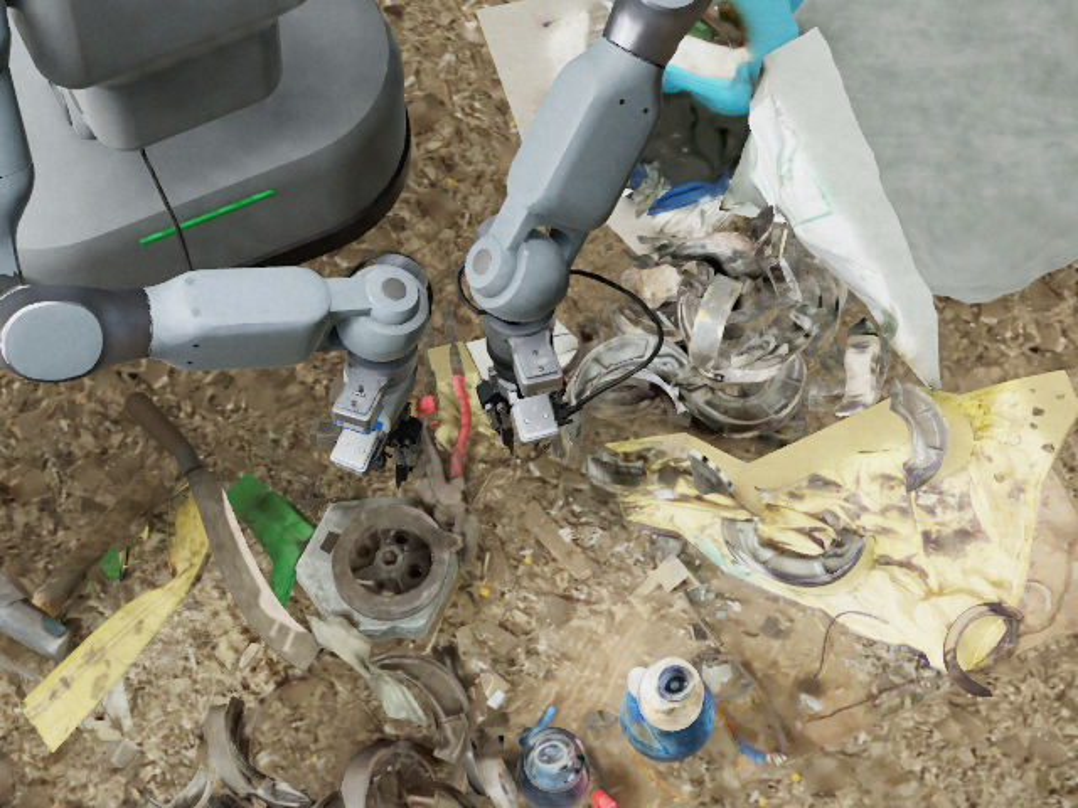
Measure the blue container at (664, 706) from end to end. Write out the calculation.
True size ~ 10.3 cm
Opposite edges: (619, 709), (715, 709)
Size in the image = 715 - 619 = 96 px
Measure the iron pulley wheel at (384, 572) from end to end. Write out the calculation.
True size ~ 13.6 cm
Opposite edges: (363, 615), (417, 508)
Size in the image = sqrt((417 - 363)**2 + (615 - 508)**2) = 120 px
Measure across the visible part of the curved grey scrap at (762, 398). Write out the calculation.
True size ~ 12.9 cm
Opposite edges: (698, 417), (804, 386)
Size in the image = sqrt((804 - 698)**2 + (417 - 386)**2) = 110 px
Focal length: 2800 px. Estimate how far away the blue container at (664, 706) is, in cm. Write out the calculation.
Depth = focal length * true size / size in the image = 2800 * 10.3 / 96 = 300.4 cm
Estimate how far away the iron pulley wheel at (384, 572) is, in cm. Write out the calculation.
Depth = focal length * true size / size in the image = 2800 * 13.6 / 120 = 317.3 cm
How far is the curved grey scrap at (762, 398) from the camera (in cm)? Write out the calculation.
Depth = focal length * true size / size in the image = 2800 * 12.9 / 110 = 328.4 cm
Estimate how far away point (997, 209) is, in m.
3.212
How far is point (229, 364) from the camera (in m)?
2.803
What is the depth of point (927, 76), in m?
3.271
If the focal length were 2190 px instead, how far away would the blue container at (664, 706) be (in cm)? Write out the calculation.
Depth = focal length * true size / size in the image = 2190 * 10.3 / 96 = 235.0 cm
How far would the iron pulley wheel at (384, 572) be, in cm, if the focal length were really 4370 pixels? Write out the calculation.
Depth = focal length * true size / size in the image = 4370 * 13.6 / 120 = 495.3 cm
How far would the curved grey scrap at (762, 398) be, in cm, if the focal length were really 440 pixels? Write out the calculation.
Depth = focal length * true size / size in the image = 440 * 12.9 / 110 = 51.6 cm
